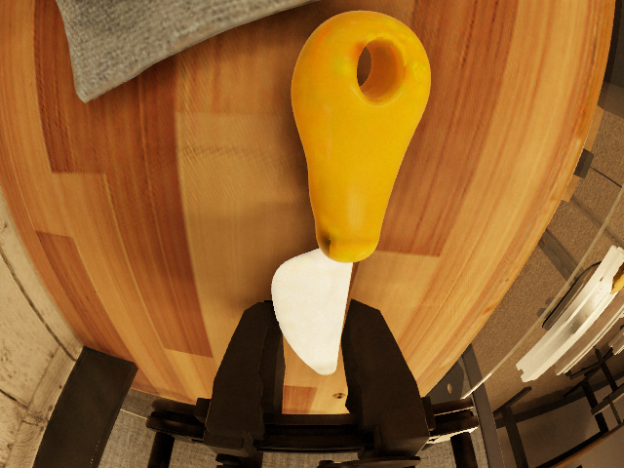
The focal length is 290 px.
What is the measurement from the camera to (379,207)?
0.198ft

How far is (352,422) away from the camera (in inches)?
2.64

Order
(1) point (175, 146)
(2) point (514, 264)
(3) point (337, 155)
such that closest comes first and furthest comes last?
(3) point (337, 155), (1) point (175, 146), (2) point (514, 264)

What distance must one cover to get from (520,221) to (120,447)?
1.063 feet

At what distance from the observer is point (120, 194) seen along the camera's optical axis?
8.2cm

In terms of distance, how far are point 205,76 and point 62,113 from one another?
0.181ft

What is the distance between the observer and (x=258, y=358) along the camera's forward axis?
7.7 cm

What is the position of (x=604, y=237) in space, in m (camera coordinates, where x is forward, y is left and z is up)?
(0.732, -1.188, -0.014)

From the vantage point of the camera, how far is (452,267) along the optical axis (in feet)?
0.33

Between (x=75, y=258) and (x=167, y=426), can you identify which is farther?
(x=75, y=258)

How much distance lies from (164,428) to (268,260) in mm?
65

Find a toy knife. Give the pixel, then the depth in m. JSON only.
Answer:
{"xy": [381, 128], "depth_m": 0.048}

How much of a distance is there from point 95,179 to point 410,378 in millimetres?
119

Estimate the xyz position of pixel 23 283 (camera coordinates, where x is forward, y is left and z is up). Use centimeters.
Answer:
(9.7, 15.3, -2.6)

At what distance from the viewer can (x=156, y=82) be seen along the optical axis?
0.06 meters

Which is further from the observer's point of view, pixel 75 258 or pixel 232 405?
pixel 75 258

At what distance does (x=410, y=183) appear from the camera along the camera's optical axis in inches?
3.17

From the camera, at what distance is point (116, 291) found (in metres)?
0.11
